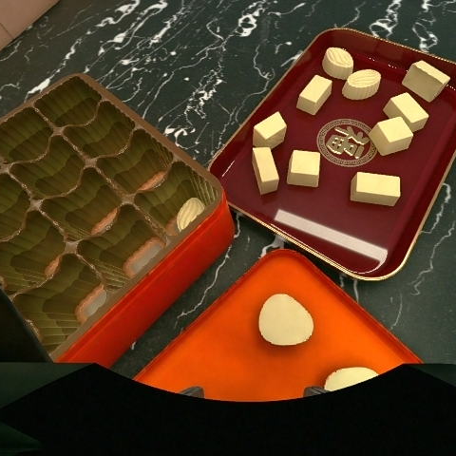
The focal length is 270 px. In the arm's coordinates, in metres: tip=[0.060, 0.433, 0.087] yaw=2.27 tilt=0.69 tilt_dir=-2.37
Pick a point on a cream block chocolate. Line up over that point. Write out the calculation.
Cream block chocolate: pixel (431, 87)
Spot straight below the gripper: (259, 364)
Offset right in the picture: about 0.165 m
Offset up in the picture: about 0.236 m
Picture right, in the arm's axes = (cos(yaw), sin(yaw)) = (cos(2.27), sin(2.27)) = (-0.644, 0.765)
Picture up, in the arm's axes = (-sin(yaw), cos(yaw)) = (-0.765, -0.644)
Move = offset right * picture right + offset up * picture up = 0.165 * (-0.644, 0.765) + 0.236 * (-0.765, -0.644) = (-0.287, -0.026) m
New position = tip + move = (0.060, 0.433) + (-0.287, -0.026) = (-0.227, 0.407) m
Distance to move = sqrt((-0.287)^2 + (-0.026)^2) = 0.288 m
Already lined up (within 0.02 m)? 0.288 >= 0.02, so no
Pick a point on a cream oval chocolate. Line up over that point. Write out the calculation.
Cream oval chocolate: pixel (339, 61)
Spot straight below the gripper: (259, 364)
Offset right in the picture: about 0.083 m
Offset up in the picture: about 0.275 m
Picture right, in the arm's axes = (cos(yaw), sin(yaw)) = (cos(2.27), sin(2.27)) = (-0.644, 0.765)
Picture up, in the arm's axes = (-sin(yaw), cos(yaw)) = (-0.765, -0.644)
Move = offset right * picture right + offset up * picture up = 0.083 * (-0.644, 0.765) + 0.275 * (-0.765, -0.644) = (-0.264, -0.114) m
New position = tip + move = (0.060, 0.433) + (-0.264, -0.114) = (-0.204, 0.319) m
Distance to move = sqrt((-0.264)^2 + (-0.114)^2) = 0.288 m
Already lined up (within 0.02 m)? 0.288 >= 0.02, so no
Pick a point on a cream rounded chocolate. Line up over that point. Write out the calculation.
Cream rounded chocolate: pixel (289, 326)
Spot straight below the gripper: (259, 364)
Offset right in the picture: about 0.020 m
Offset up in the picture: about 0.025 m
Picture right, in the arm's axes = (cos(yaw), sin(yaw)) = (cos(2.27), sin(2.27)) = (-0.644, 0.765)
Picture up, in the arm's axes = (-sin(yaw), cos(yaw)) = (-0.765, -0.644)
Move = offset right * picture right + offset up * picture up = 0.020 * (-0.644, 0.765) + 0.025 * (-0.765, -0.644) = (-0.032, -0.001) m
New position = tip + move = (0.060, 0.433) + (-0.032, -0.001) = (0.028, 0.432) m
Distance to move = sqrt((-0.032)^2 + (-0.001)^2) = 0.032 m
Already lined up (within 0.02 m)? 0.032 >= 0.02, so no
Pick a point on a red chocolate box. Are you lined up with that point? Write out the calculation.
Red chocolate box: pixel (104, 337)
Spot straight below the gripper: (259, 364)
Offset right in the picture: about -0.089 m
Offset up in the picture: about 0.017 m
Picture right, in the arm's axes = (cos(yaw), sin(yaw)) = (cos(2.27), sin(2.27)) = (-0.644, 0.765)
Picture up, in the arm's axes = (-sin(yaw), cos(yaw)) = (-0.765, -0.644)
Move = offset right * picture right + offset up * picture up = -0.089 * (-0.644, 0.765) + 0.017 * (-0.765, -0.644) = (0.044, -0.079) m
New position = tip + move = (0.060, 0.433) + (0.044, -0.079) = (0.104, 0.354) m
Distance to move = sqrt(0.044^2 + (-0.079)^2) = 0.090 m
Lined up (within 0.02 m)? 0.090 >= 0.02, so no
